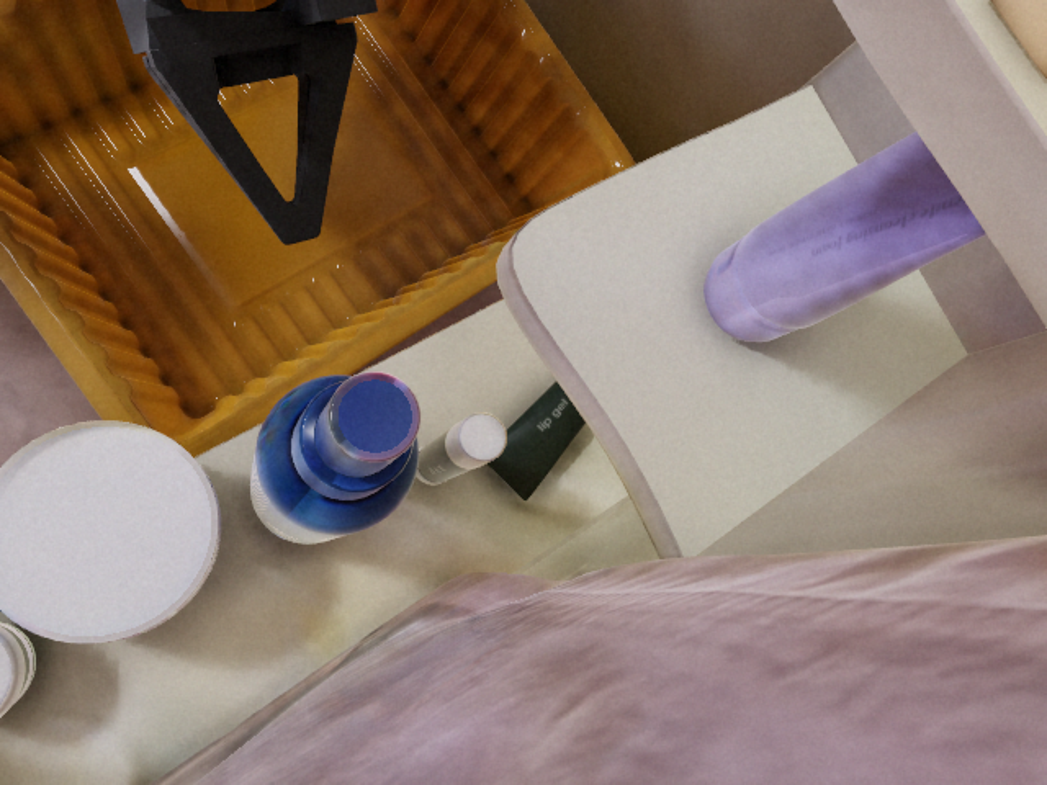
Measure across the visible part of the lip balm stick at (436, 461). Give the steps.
Real size: about 1.5 cm
Opposite edges: (427, 443), (447, 480)
Size in the image = sqrt((447 - 427)^2 + (480 - 443)^2) = 42 px
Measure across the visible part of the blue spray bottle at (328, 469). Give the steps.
Real size: about 3.8 cm
Opposite edges: (268, 414), (382, 519)
Size in the image = sqrt((382 - 268)^2 + (519 - 414)^2) = 155 px
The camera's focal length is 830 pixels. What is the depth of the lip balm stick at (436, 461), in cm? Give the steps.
Depth = focal length * real size / size in the image = 830 * 1.5 / 42 = 29.6 cm
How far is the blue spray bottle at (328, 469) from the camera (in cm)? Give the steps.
Depth = focal length * real size / size in the image = 830 * 3.8 / 155 = 20.3 cm
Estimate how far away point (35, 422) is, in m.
0.361
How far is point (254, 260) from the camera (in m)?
0.406
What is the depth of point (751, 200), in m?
0.234
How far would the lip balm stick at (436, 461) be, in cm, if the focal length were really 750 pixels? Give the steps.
Depth = focal length * real size / size in the image = 750 * 1.5 / 42 = 26.8 cm
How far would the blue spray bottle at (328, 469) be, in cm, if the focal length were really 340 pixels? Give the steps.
Depth = focal length * real size / size in the image = 340 * 3.8 / 155 = 8.3 cm
